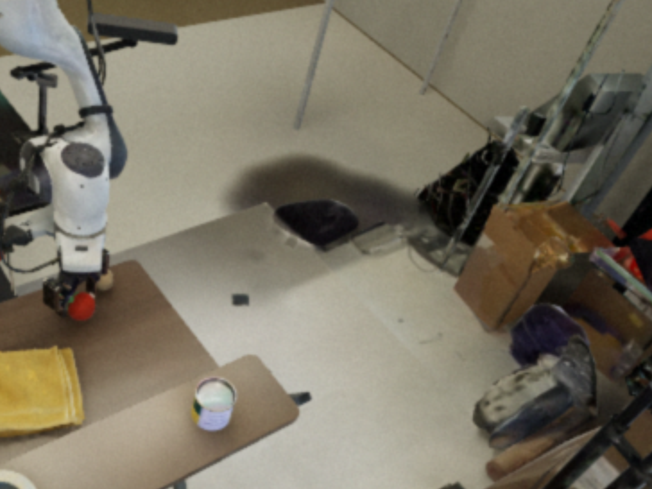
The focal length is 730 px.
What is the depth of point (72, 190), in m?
1.153
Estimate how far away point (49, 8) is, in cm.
110.6
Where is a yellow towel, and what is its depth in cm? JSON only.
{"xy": [9, 407], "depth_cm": 124.0}
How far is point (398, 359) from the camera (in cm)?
247.5
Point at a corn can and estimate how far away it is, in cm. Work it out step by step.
Position in the image: (217, 398)
Opposite edges: (208, 429), (219, 378)
Span in the image = sqrt((219 - 208)^2 + (429 - 378)^2) = 52 px
True span: about 8.2 cm
Depth = focal length * true span / span in the image = 730 * 8.2 / 52 = 115.1 cm
